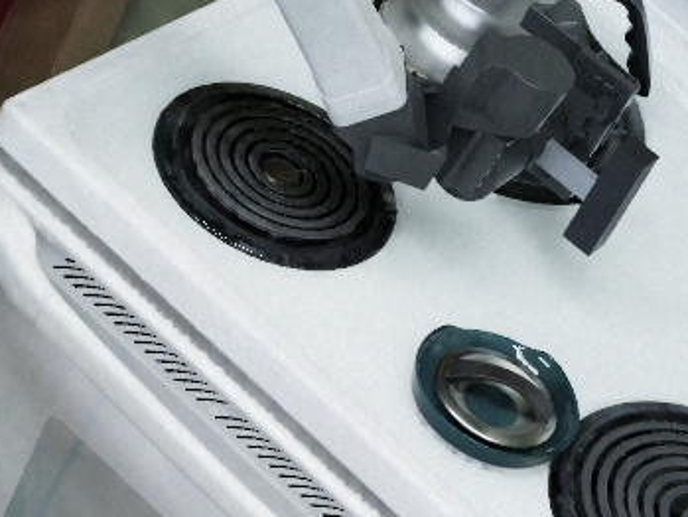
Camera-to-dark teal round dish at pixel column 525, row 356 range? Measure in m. around 2.83 m
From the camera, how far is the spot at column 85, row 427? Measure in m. around 2.90 m
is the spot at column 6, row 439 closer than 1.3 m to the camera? no
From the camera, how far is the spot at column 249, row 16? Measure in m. around 3.02 m
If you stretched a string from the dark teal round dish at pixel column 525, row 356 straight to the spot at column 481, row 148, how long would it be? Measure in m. around 0.17 m
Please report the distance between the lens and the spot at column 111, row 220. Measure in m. around 2.80 m
